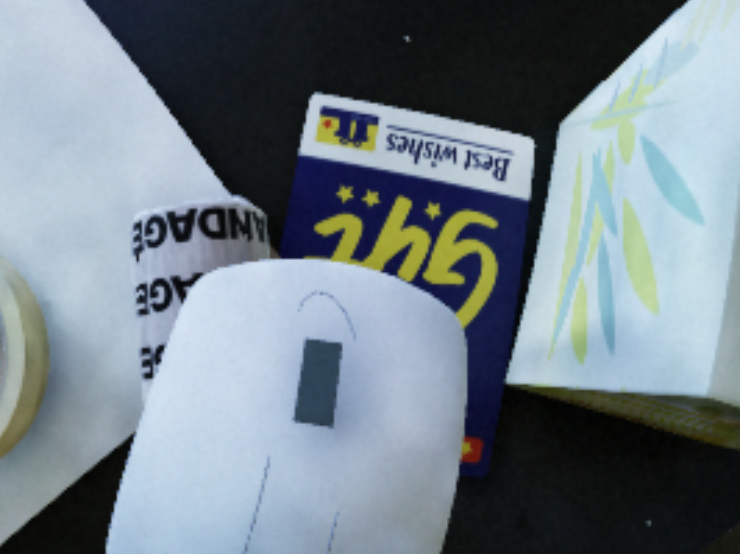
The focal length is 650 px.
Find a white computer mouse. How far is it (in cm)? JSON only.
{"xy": [296, 471], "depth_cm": 10.0}
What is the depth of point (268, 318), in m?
0.115
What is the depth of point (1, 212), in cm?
24.2
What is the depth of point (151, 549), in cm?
10.1
